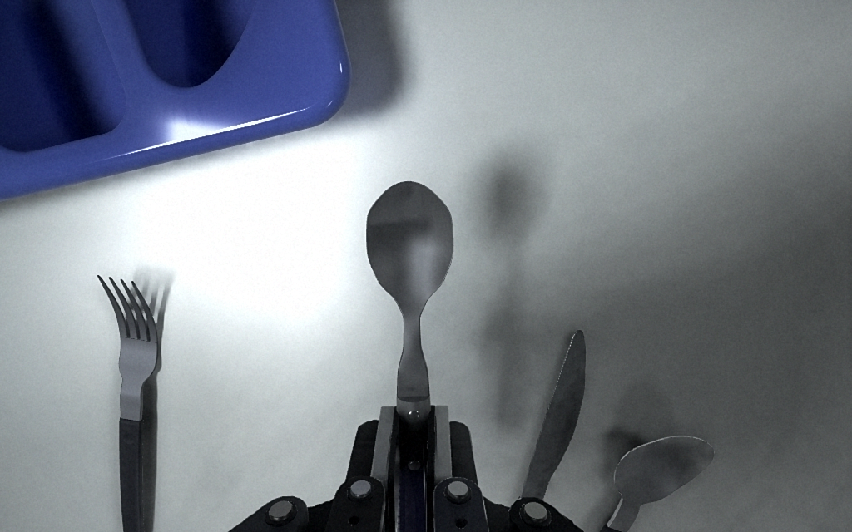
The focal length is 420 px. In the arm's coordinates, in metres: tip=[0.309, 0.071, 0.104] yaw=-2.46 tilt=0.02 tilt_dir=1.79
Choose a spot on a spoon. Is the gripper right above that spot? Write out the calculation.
Spoon: pixel (673, 468)
Going straight down, the gripper lands at: (419, 341)
Offset right in the picture ≈ 0.141 m
Offset up in the picture ≈ -0.073 m
Picture right, in the arm's axes = (cos(yaw), sin(yaw)) = (cos(-2.46), sin(-2.46)) = (-0.777, -0.630)
Picture up, in the arm's axes = (-sin(yaw), cos(yaw)) = (0.630, -0.777)
Move = offset right × picture right + offset up × picture up = 0.141 × (-0.777, -0.630) + (-0.073) × (0.630, -0.777) = (-0.156, -0.032) m
Target = tip + move = (0.309, 0.071) + (-0.156, -0.032) = (0.153, 0.039) m
Length of the move = √((-0.156)² + (-0.032)²) = 0.159 m
Lined up (within 0.02 m)? 0.159 ≥ 0.02, so no
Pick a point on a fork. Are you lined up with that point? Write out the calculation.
Fork: pixel (135, 351)
Going straight down, the gripper lands at: (419, 341)
Offset right in the picture ≈ -0.149 m
Offset up in the picture ≈ -0.004 m
Picture right, in the arm's axes = (cos(yaw), sin(yaw)) = (cos(-2.46), sin(-2.46)) = (-0.777, -0.630)
Picture up, in the arm's axes = (-sin(yaw), cos(yaw)) = (0.630, -0.777)
Move = offset right × picture right + offset up × picture up = -0.149 × (-0.777, -0.630) + (-0.004) × (0.630, -0.777) = (0.113, 0.097) m
Target = tip + move = (0.309, 0.071) + (0.113, 0.097) = (0.422, 0.168) m
Length of the move = √(0.113² + 0.097²) = 0.149 m
Lined up (within 0.02 m)? 0.149 ≥ 0.02, so no
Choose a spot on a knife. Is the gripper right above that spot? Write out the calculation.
Knife: pixel (551, 445)
Going straight down, the gripper lands at: (419, 341)
Offset right in the picture ≈ 0.072 m
Offset up in the picture ≈ -0.060 m
Picture right, in the arm's axes = (cos(yaw), sin(yaw)) = (cos(-2.46), sin(-2.46)) = (-0.777, -0.630)
Picture up, in the arm's axes = (-sin(yaw), cos(yaw)) = (0.630, -0.777)
Move = offset right × picture right + offset up × picture up = 0.072 × (-0.777, -0.630) + (-0.060) × (0.630, -0.777) = (-0.094, 0.001) m
Target = tip + move = (0.309, 0.071) + (-0.094, 0.001) = (0.215, 0.072) m
Length of the move = √((-0.094)² + 0.001²) = 0.094 m
Lined up (within 0.02 m)? 0.094 ≥ 0.02, so no
